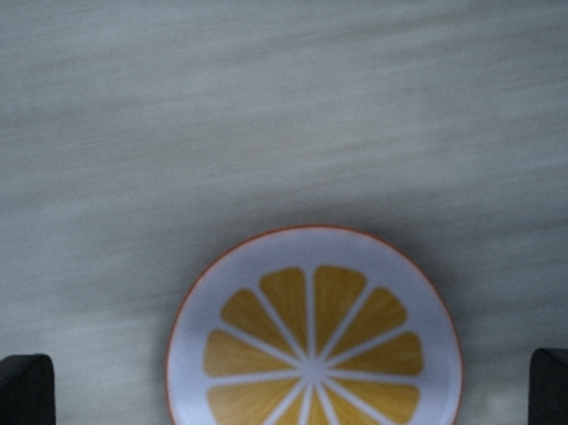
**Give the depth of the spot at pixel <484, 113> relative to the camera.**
about 115 mm

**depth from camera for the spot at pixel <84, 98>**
about 116 mm

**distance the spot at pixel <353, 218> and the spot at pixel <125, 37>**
about 57 mm

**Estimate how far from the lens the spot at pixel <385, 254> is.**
about 113 mm

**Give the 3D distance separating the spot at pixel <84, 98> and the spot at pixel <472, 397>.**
about 97 mm

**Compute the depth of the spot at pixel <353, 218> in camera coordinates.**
about 117 mm

